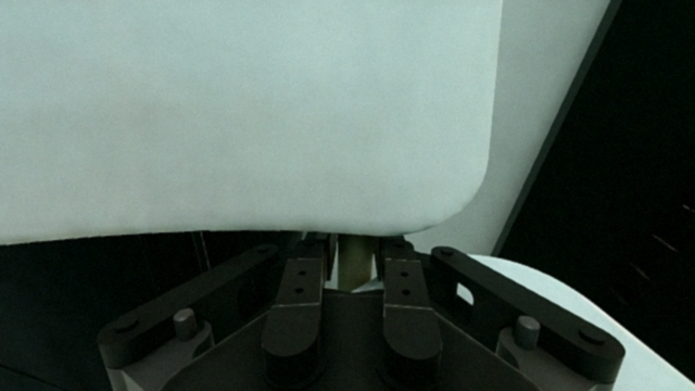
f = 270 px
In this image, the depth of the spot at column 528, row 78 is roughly 18in.
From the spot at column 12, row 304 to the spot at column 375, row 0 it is 20in.
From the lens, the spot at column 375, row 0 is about 3in away.
